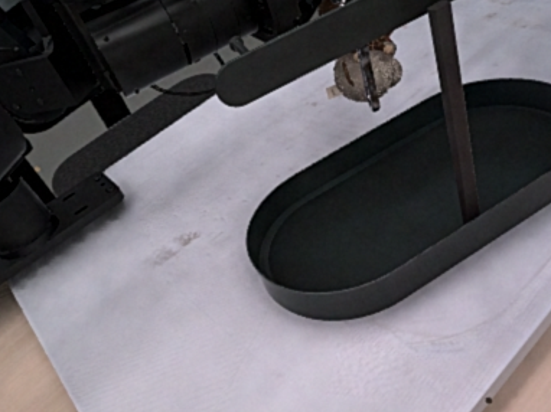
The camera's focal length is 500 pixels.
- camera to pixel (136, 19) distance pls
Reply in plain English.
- Depth: 31.9 cm.
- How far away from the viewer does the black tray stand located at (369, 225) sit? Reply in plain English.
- I'd say 40.5 cm.
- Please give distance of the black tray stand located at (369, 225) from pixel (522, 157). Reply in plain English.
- Just about 13.9 cm.
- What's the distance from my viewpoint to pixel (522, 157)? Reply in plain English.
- Its depth is about 40.6 cm.
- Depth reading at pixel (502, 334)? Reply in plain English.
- About 30.3 cm from the camera.
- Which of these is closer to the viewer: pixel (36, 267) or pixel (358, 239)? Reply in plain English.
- The nearer one is pixel (358, 239).
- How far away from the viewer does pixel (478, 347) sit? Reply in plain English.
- Around 30.2 cm.
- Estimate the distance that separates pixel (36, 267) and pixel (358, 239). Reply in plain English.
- I get 33.4 cm.
